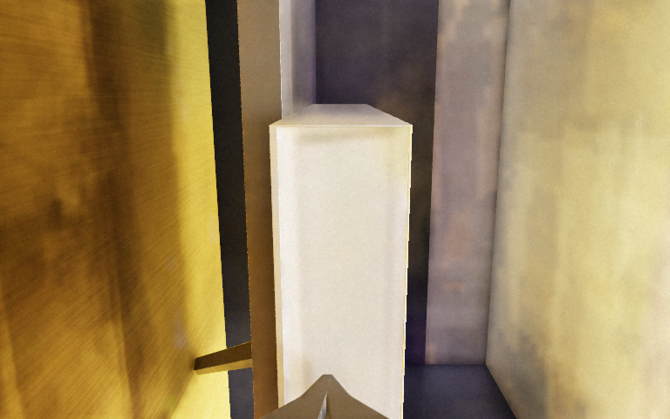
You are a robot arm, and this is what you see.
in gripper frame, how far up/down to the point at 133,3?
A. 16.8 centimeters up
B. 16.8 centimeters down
A

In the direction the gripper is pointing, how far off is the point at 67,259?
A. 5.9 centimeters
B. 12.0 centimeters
B

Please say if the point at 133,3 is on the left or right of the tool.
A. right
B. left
B

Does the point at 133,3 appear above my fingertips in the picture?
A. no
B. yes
B

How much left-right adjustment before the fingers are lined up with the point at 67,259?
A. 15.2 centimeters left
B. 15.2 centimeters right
A

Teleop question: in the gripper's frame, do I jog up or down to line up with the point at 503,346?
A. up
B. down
B

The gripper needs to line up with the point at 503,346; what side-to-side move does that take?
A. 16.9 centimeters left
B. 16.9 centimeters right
B

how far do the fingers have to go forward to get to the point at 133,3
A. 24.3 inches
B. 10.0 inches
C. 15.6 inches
B

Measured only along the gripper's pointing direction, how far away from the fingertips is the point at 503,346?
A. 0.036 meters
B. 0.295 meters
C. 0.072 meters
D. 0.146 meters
B

